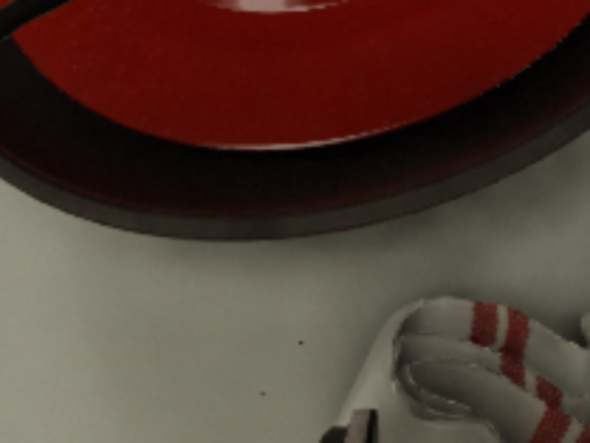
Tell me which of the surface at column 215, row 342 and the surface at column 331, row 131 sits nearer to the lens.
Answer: The surface at column 331, row 131
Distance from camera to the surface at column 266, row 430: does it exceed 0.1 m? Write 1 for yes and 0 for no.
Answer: 1
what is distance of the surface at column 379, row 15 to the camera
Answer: ~0.190 m
